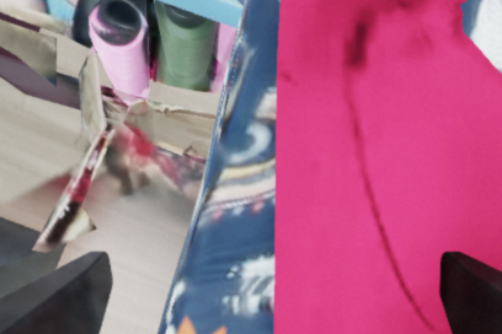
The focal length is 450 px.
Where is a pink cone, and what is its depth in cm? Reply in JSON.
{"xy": [115, 25], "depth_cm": 51.8}
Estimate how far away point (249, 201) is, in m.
0.12
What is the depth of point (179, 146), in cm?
73.9
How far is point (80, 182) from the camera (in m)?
0.54
